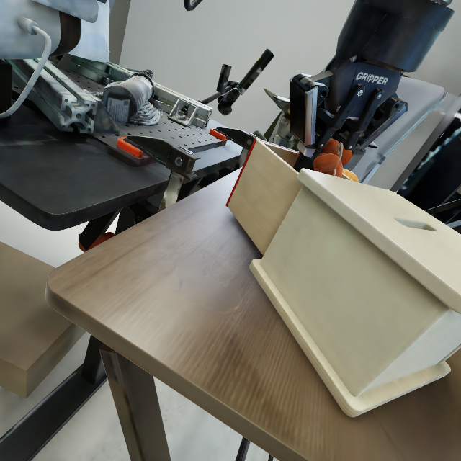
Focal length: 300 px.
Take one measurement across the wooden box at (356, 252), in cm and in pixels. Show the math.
Actual span ≈ 27.1 cm
Edge pixels: (287, 147), (438, 378)
Span in pixels = √((438 − 287)² + (378 − 147)²) = 276 px
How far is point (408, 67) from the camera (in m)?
0.242
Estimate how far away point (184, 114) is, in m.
0.583
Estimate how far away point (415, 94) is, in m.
1.238
